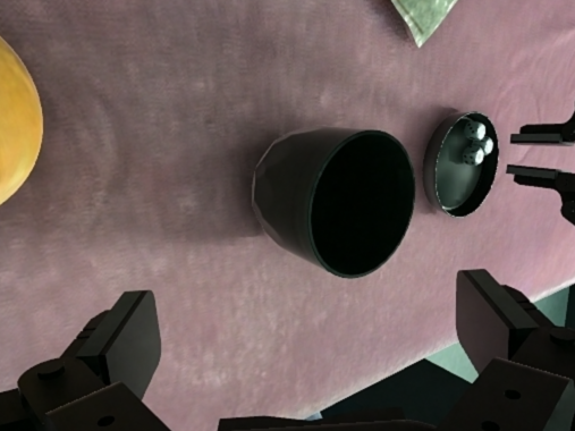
depth from camera for the black container at (309, 178)
(a) 24.0 cm
(b) 6.0 cm
(c) 12.0 cm
(d) 48.1 cm
a
is the spot at pixel (508, 393) closer than 5 cm to the camera
(a) No
(b) Yes
a
What's the straight distance from the spot at pixel (255, 186) over to the black container at (309, 178)?
(a) 4.5 cm
(b) 2.9 cm
(c) 7.1 cm
a
